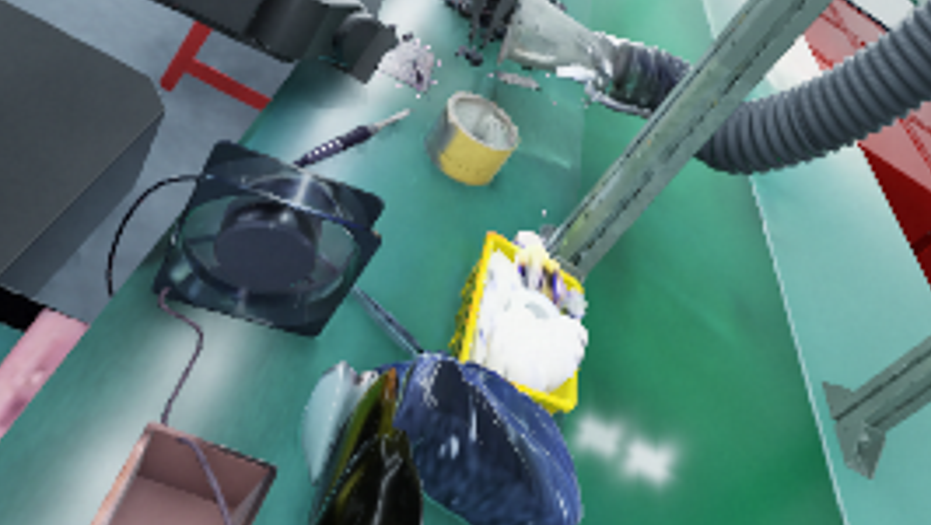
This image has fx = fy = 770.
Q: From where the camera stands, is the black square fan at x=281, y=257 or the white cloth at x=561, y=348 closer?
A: The black square fan
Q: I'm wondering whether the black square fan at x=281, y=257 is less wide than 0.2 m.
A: Yes
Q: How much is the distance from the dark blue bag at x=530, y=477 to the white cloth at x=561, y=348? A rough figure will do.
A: About 0.14 m
